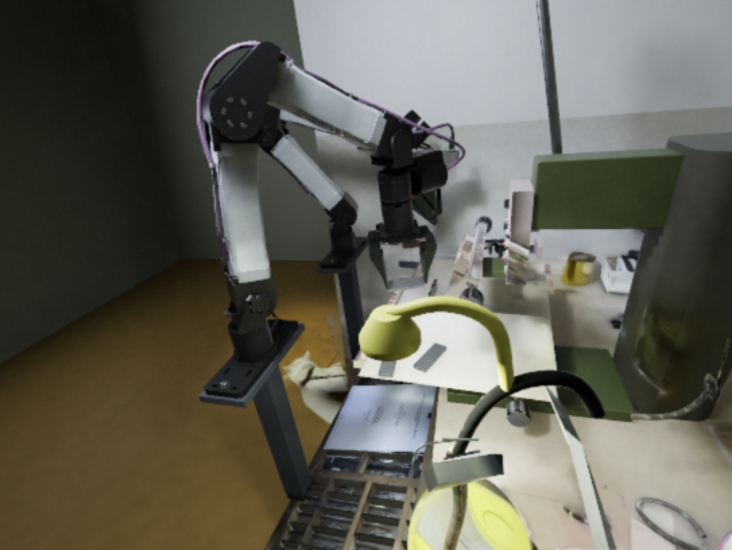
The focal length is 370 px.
**Question:** Please verify whether the lens is less than 200 mm from the yellow desk lamp @ 479,546.
**Answer:** No.

**Question:** camera to the yellow cylinder @ 573,274 longer than camera to the long metal fixture @ 465,282?
**Answer:** Yes.

**Question:** Estimate the distance between the camera and the spot at 413,55.
**Answer:** 971 mm.

**Question:** What distance is the spot at 374,444 from the camera at?
**Answer:** 870 mm.

